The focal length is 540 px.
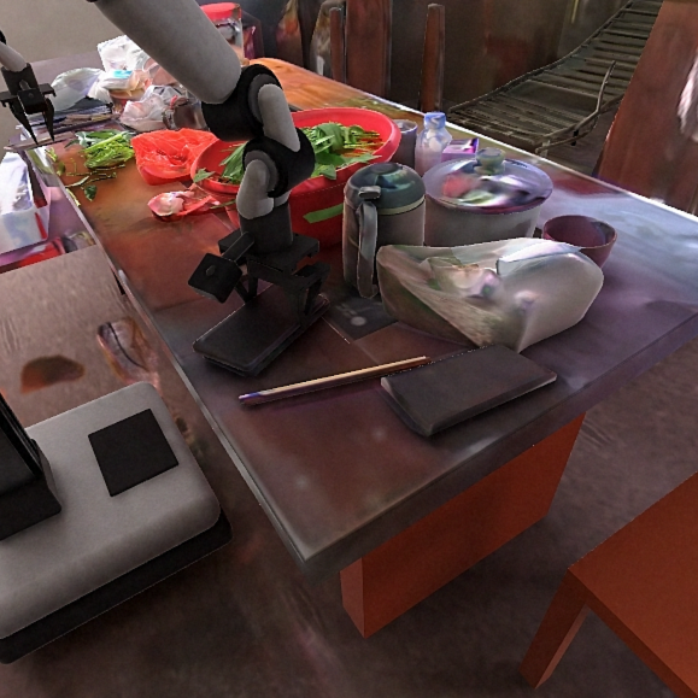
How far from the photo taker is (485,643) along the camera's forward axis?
1048 millimetres

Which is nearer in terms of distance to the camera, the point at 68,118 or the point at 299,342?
the point at 299,342

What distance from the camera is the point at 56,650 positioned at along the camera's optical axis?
3.443ft

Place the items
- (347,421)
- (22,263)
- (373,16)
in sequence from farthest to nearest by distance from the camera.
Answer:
(373,16) > (22,263) > (347,421)

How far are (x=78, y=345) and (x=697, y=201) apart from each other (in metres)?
1.88

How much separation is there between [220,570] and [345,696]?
370 millimetres

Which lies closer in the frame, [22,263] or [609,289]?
[609,289]

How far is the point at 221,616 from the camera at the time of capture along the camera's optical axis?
109.6 centimetres

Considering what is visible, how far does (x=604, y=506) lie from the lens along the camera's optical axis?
1.27 metres

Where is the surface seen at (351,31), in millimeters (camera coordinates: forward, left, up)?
(1939, -5, 1107)

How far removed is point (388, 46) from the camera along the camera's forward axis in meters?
1.90

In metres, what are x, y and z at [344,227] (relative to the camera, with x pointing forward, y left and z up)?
(0.719, 0.007, 0.159)

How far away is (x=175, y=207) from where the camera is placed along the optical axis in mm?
917

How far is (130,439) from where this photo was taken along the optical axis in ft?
3.92

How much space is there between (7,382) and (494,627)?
5.094ft

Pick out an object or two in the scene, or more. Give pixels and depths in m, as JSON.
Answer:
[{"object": "black phone", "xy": [270, 326], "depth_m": 0.651}, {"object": "black case", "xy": [418, 393], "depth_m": 0.571}]

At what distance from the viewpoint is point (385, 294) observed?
2.252 ft

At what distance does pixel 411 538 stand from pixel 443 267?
1.615ft
